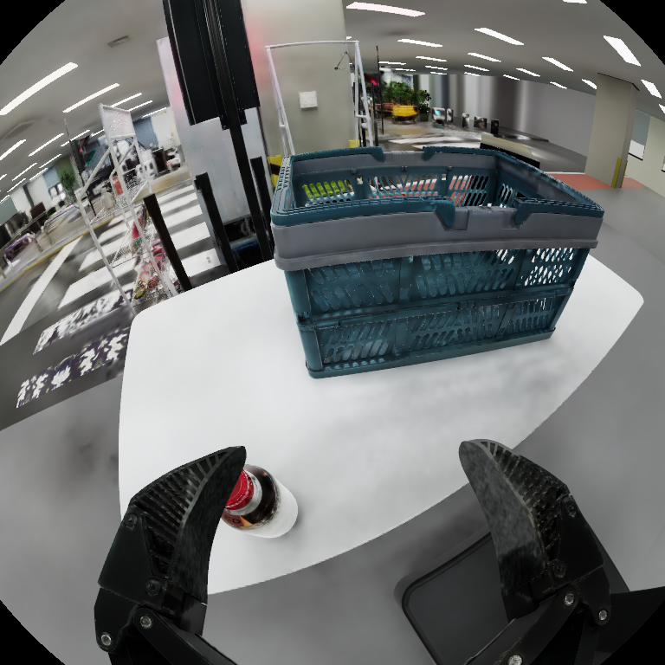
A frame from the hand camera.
Query: How far is the spot at pixel (456,158) located from the spot at pixel (557,219) (millimeters)? Leave out the unit.
Result: 288
Query: Find the depth of the red capped bottle seen at (280,511). Use millimeters. Leave out the unit.
Result: 229
Query: Estimate the camera's range to the dark teal crate seen at (453,287). Use millimeters. Leave out the unit.
Result: 532
